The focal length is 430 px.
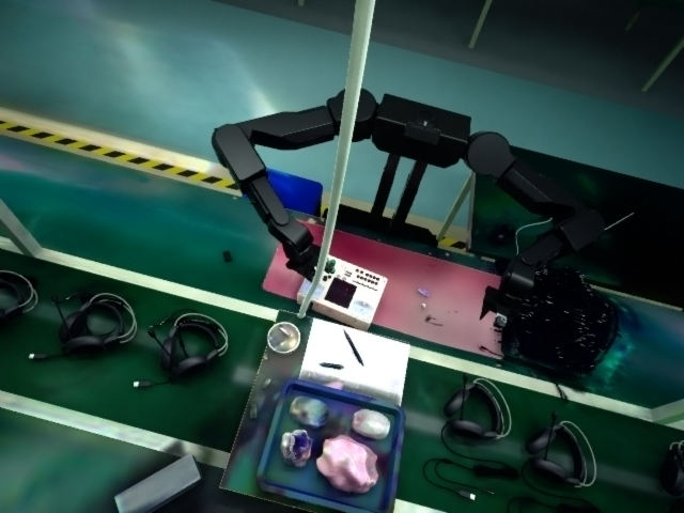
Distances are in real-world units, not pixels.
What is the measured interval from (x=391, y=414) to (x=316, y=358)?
25.5 centimetres

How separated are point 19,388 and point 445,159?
4.358 feet

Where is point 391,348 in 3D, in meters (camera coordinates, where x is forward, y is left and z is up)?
(1.266, -0.147, -0.274)

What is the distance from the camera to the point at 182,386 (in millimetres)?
1201

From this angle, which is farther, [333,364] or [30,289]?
[30,289]

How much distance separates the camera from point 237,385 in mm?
1221

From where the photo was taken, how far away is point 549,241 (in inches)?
46.52

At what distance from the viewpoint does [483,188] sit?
1739 mm

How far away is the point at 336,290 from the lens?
52.66 inches

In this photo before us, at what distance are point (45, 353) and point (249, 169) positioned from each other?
780 mm

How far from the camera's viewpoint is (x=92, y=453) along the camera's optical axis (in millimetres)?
1085

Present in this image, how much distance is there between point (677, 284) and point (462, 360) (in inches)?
36.81

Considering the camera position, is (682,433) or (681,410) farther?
(682,433)

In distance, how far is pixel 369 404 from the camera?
1.15m

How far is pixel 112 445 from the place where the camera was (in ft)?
3.61

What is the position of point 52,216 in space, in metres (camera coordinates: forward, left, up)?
(1.441, 0.975, 0.135)

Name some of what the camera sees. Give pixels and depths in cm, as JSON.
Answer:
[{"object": "black headset", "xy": [461, 394], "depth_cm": 120.5}]

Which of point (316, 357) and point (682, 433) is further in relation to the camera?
point (682, 433)
